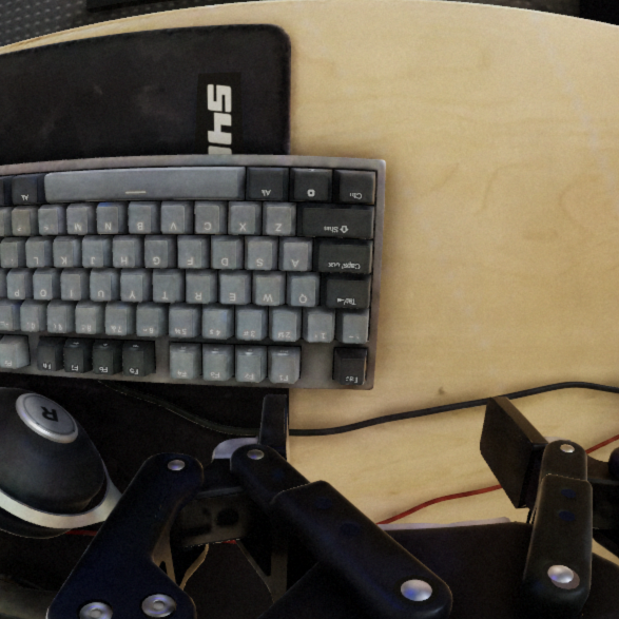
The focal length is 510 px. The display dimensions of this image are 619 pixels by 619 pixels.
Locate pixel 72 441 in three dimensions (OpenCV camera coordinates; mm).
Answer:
(-143, 79, 274)

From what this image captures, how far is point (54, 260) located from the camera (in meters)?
0.27

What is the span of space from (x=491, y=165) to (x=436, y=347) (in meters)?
0.12

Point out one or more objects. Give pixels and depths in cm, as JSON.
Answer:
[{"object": "black cable", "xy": [616, 389], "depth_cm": 32.6}]

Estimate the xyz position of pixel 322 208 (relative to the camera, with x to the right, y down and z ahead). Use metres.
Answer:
(0.007, -0.053, 0.264)

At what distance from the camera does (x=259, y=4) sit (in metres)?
0.26

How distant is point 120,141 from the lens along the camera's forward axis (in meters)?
0.28

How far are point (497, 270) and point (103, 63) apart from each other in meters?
0.28

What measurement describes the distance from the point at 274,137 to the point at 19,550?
397mm

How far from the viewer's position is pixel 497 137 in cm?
28.5

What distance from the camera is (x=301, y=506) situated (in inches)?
3.51

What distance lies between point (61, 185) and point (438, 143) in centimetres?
22.0

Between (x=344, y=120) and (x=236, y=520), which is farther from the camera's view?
(x=344, y=120)

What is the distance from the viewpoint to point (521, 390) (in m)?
0.33

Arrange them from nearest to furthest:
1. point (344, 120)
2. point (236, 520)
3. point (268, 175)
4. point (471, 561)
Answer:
point (471, 561) → point (236, 520) → point (268, 175) → point (344, 120)

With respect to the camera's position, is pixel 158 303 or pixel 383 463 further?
pixel 383 463

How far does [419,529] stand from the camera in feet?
0.30

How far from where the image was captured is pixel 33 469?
0.784 feet
